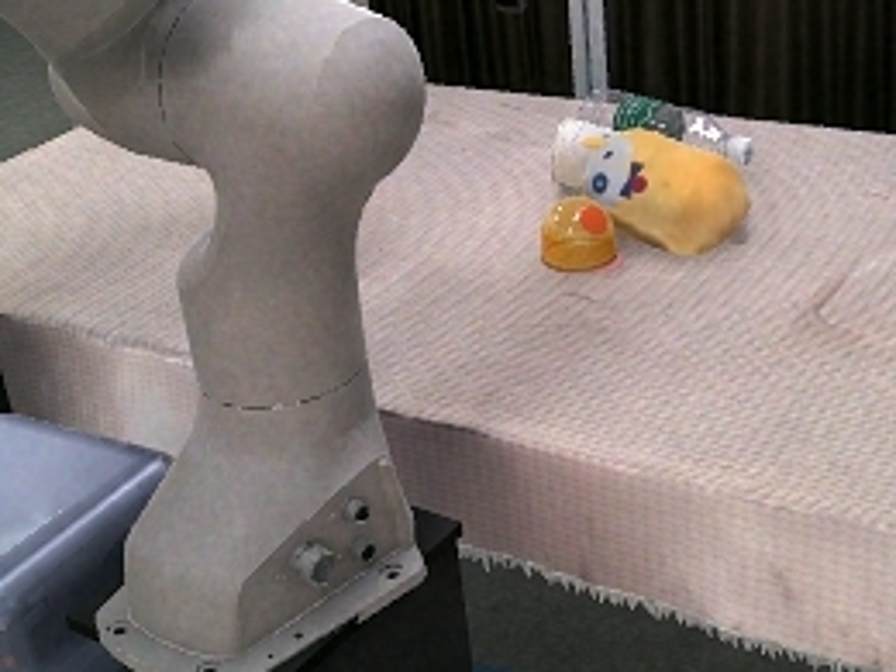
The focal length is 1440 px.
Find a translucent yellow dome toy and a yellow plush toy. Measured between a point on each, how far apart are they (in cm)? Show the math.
Translucent yellow dome toy: at (584, 246), depth ~ 134.3 cm
Yellow plush toy: at (677, 191), depth ~ 136.3 cm
Offset across the image ~ 10.3 cm
Depth offset = 136.3 - 134.3 = 2.0 cm
Total distance = sqrt(offset across the image**2 + depth offset**2) = sqrt(10.3**2 + 2.0**2) = 10.5 cm
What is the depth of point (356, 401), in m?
0.92
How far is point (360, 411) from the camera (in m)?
0.92
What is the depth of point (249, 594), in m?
0.87
